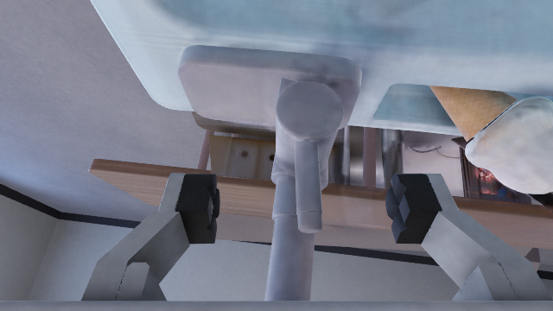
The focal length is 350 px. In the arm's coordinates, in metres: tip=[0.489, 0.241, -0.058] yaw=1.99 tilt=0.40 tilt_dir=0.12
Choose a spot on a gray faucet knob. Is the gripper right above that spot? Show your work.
Gray faucet knob: at (321, 112)
Going straight down, the gripper lands at: (306, 147)
Offset right in the picture ≈ 0.003 m
Offset up in the picture ≈ 0.006 m
Picture right, in the arm's axes = (cos(yaw), sin(yaw)) = (cos(1.99), sin(1.99)) = (-0.407, 0.913)
Picture up, in the arm's axes = (-sin(yaw), cos(yaw)) = (-0.913, -0.407)
Move = offset right × picture right + offset up × picture up = 0.003 × (-0.407, 0.913) + 0.006 × (-0.913, -0.407) = (-0.007, 0.000) m
New position = tip + move = (0.489, 0.241) + (-0.007, 0.000) = (0.482, 0.241) m
Length of the move = √((-0.007)² + 0.000²) = 0.007 m
Lined up (within 0.02 m)? 0.007 < 0.02, so yes
